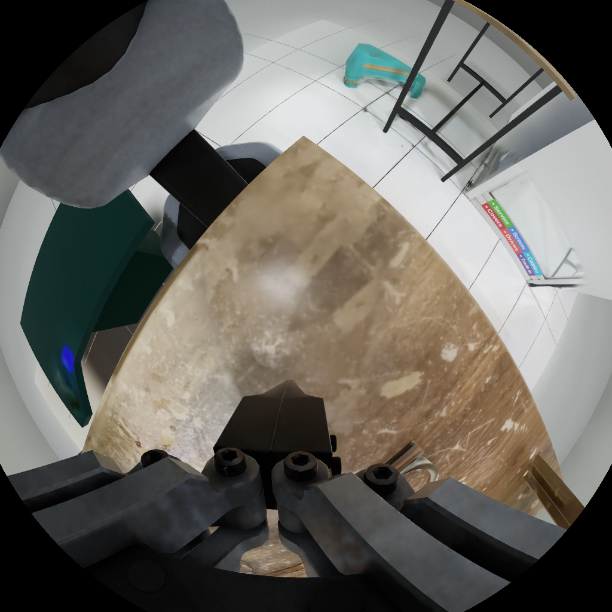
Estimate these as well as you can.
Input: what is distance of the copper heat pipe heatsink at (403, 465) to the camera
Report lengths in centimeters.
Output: 12.4 cm
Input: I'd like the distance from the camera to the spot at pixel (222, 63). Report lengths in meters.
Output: 0.092 m
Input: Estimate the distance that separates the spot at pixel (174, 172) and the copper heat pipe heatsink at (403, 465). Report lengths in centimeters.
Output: 54.8 cm
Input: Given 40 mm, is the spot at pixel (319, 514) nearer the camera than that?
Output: Yes
